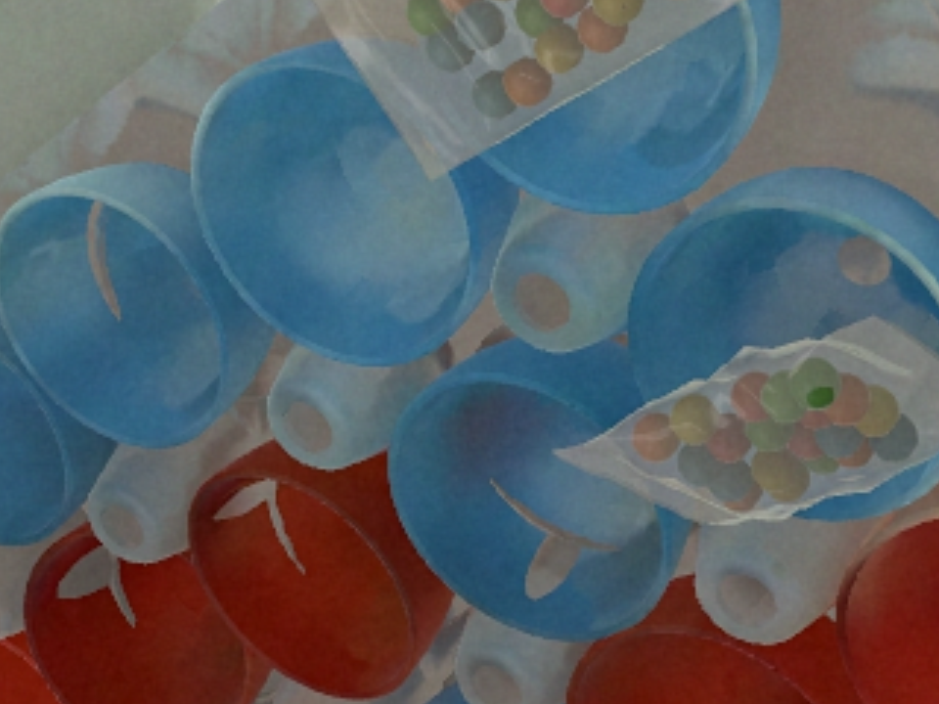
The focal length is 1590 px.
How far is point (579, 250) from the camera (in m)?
0.132
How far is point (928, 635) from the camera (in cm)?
14.7
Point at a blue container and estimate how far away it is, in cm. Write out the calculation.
Position in the image: (154, 221)
Edge pixels: (58, 182), (198, 436)
Apparent size = sqrt((198 - 58)^2 + (436 - 182)^2) = 290 px
Physical size ≈ 2.9 cm
Depth = focal length * physical size / apparent size = 1590 * 2.9 / 290 = 15.9 cm
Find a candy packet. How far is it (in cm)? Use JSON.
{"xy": [808, 432], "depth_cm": 11.6}
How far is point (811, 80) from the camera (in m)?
0.130
